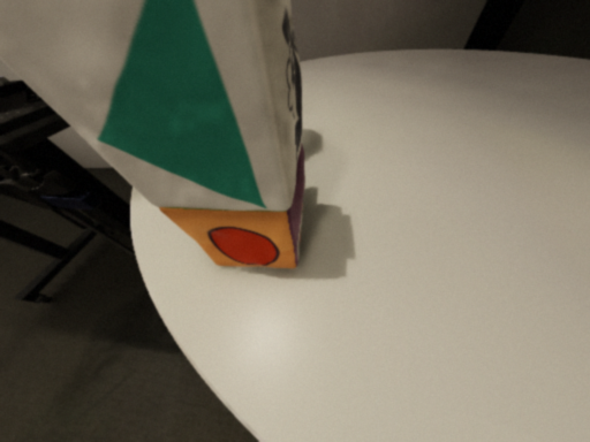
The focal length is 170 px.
Depth reading at the spot at pixel (236,335)? Spell it out.
One hundred twenty-one millimetres.
Find the depth of the spot at pixel (428,192). Spell it out.
One hundred eighty-nine millimetres.
Which one is more distant from the lens: the spot at pixel (530,211) or the spot at pixel (394,84)?
The spot at pixel (394,84).
Work out which of the spot at pixel (456,374) and the spot at pixel (443,225) is closer to the camera.
The spot at pixel (456,374).
distance camera the spot at pixel (517,250)
Spell it out.
One hundred forty-two millimetres.
